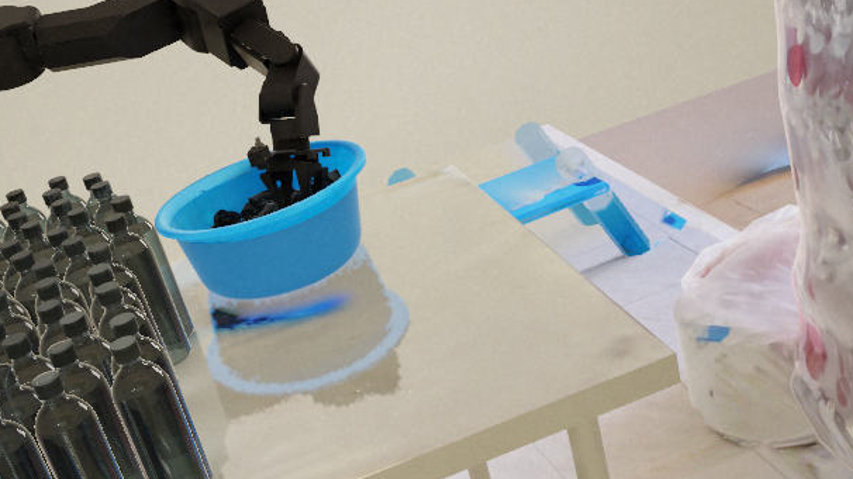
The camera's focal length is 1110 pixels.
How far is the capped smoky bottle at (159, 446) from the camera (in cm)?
112.8
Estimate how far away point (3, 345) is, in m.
1.194
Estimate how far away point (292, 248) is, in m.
1.615
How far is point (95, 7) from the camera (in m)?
1.884
